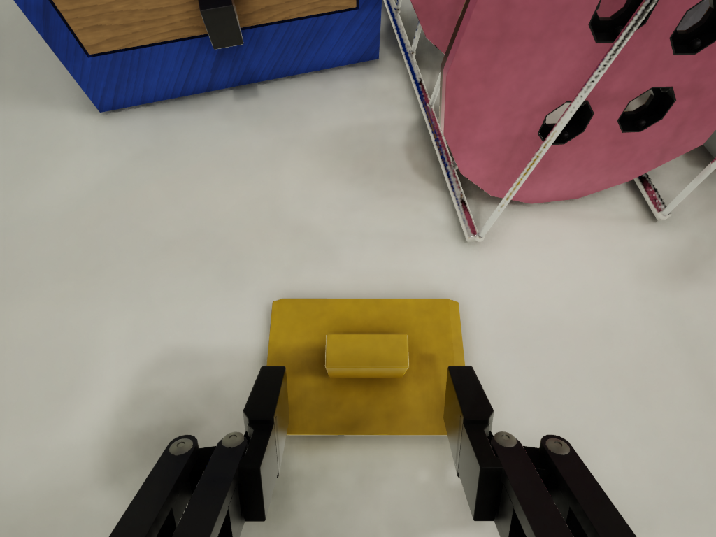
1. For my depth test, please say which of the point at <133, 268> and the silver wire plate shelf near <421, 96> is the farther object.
the silver wire plate shelf near <421, 96>
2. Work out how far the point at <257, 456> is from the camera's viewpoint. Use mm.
~80 millimetres
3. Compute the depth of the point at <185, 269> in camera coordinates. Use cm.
~16.4 centimetres
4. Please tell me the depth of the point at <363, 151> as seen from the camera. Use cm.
~18.8 centimetres
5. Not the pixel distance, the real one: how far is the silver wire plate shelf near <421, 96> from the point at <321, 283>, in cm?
~10.4 centimetres
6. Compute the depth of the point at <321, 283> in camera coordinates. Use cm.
~16.1 centimetres
